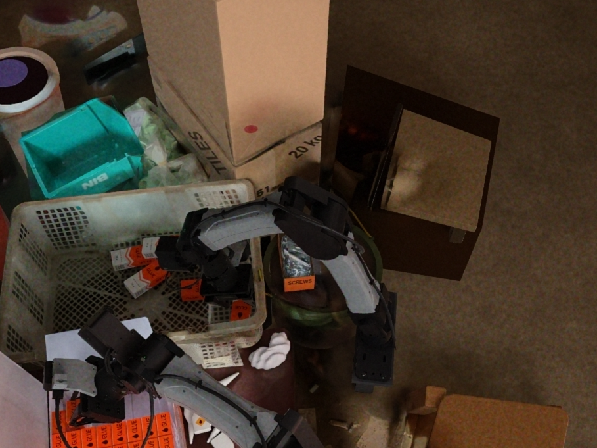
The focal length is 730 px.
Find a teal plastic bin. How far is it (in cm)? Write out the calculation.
Location: (105, 161)
Edge pixels: (36, 179), (131, 127)
Span in the image = √((131 − 36)² + (179 − 127)²) = 108 px
Physical span ≈ 23.0 cm
Distance from the camera = focal length × physical span / span in the image = 730 × 23.0 / 108 = 155.5 cm
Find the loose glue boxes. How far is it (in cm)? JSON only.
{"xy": [144, 282], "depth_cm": 156.2}
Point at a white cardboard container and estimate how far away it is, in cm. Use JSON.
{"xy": [11, 410], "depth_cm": 109.0}
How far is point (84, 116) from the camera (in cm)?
163.9
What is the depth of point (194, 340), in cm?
141.2
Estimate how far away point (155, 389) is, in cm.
103.0
